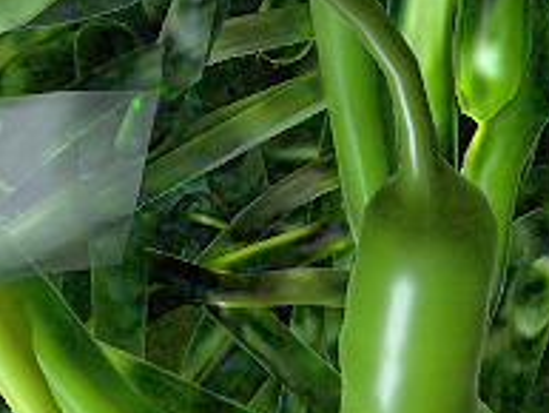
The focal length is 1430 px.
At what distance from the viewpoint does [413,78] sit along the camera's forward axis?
4.67 inches

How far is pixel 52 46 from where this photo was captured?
26.5cm

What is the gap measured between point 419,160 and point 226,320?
0.138m

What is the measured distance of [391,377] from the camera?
0.429 ft

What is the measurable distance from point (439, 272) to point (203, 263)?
13.9 cm

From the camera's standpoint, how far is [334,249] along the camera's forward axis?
253 millimetres

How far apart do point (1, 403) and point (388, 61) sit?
170 mm

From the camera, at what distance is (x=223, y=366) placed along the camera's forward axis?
0.308 m

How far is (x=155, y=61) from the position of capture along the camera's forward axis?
22.2 centimetres

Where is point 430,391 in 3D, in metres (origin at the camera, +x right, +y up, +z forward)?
(0.014, -0.017, 0.131)

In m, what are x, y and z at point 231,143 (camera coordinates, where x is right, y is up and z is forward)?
(-0.007, 0.010, 0.233)

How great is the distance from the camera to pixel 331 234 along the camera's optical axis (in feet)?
0.827

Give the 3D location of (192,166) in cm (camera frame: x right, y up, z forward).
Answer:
(-1.3, 0.6, 23.3)

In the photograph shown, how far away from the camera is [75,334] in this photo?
232 mm

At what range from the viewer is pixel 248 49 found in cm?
22.3
